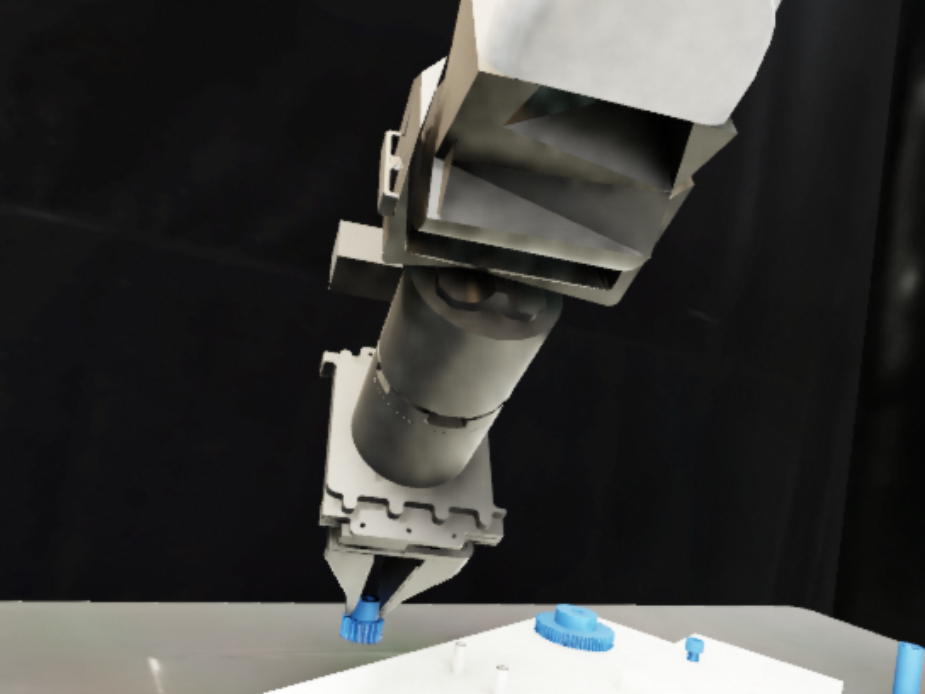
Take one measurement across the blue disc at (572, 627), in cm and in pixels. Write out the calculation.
Actual size ≈ 6.3 cm
Edge pixels: (535, 621), (615, 634)
Apparent size = √((615 - 535)² + (634 - 621)²) = 81 px
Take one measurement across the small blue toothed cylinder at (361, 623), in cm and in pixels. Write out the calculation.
Actual size ≈ 2.5 cm
Edge pixels: (359, 642), (366, 593)
Apparent size = √((366 - 359)² + (642 - 593)²) = 49 px
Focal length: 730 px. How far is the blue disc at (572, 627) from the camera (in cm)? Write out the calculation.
Depth = focal length × actual size / apparent size = 730 × 6.3 / 81 = 56.8 cm
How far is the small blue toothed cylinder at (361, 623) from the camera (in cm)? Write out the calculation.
Depth = focal length × actual size / apparent size = 730 × 2.5 / 49 = 37.2 cm
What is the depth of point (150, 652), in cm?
43.8
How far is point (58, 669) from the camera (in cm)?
39.7
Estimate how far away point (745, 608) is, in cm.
80.5
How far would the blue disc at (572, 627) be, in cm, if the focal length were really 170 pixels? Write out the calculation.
Depth = focal length × actual size / apparent size = 170 × 6.3 / 81 = 13.2 cm
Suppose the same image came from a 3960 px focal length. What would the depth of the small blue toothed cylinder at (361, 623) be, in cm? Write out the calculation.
Depth = focal length × actual size / apparent size = 3960 × 2.5 / 49 = 202.0 cm
